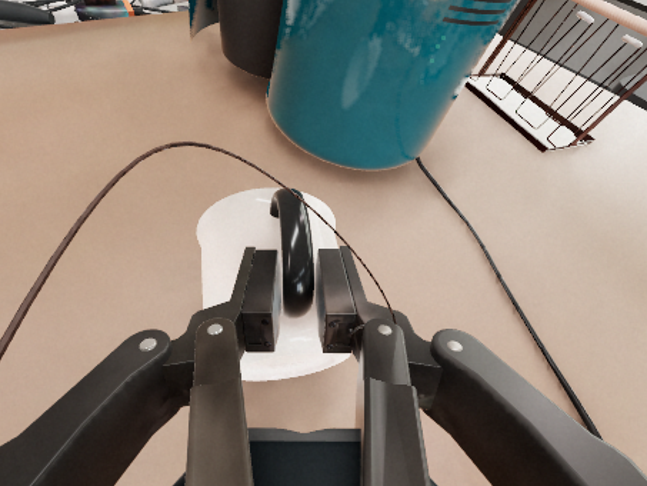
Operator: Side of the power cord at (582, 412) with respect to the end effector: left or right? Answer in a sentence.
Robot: Aligning the TCP with the power cord at (582, 412) requires a shift to the right.
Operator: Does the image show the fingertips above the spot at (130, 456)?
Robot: Yes.
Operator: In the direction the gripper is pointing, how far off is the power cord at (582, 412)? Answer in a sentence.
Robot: Looking down the gripper's axis, the fingertips are behind the power cord at (582, 412) by 0.035 m.
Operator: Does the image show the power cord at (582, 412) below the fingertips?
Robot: Yes.
